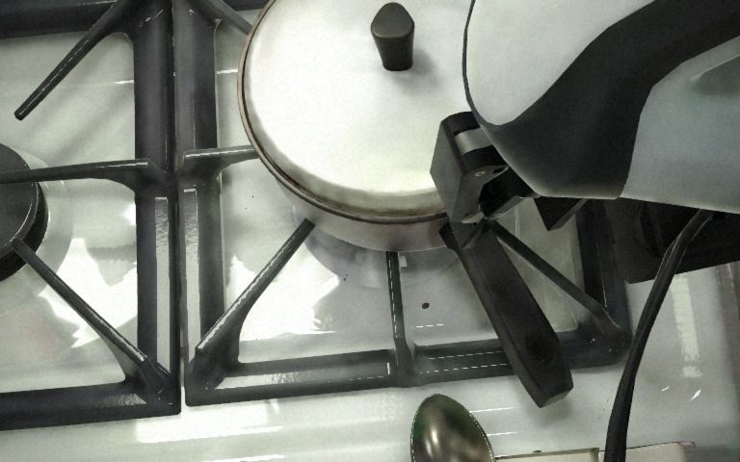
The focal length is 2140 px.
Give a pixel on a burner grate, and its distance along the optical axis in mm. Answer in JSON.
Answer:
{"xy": [213, 331], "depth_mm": 1065}

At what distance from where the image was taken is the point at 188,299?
43.28 inches

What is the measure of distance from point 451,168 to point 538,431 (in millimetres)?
201

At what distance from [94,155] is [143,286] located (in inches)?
4.27

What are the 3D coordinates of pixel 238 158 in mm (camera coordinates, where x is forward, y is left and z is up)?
(1118, 69, 38)

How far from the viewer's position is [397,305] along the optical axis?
3.492 feet

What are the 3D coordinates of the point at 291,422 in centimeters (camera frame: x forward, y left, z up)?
(107.1, 3.9, -9.6)

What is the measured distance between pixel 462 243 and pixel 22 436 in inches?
10.05

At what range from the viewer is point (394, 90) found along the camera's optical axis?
1040mm

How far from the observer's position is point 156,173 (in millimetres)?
1122

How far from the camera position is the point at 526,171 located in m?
0.697

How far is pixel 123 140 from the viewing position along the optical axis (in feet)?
3.906

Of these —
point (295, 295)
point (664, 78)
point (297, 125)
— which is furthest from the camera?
point (295, 295)

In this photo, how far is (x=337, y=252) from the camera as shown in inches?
44.84

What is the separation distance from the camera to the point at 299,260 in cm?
114.2

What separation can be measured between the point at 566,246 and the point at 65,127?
11.48 inches

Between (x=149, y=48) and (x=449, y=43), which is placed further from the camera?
(x=149, y=48)

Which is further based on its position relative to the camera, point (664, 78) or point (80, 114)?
point (80, 114)
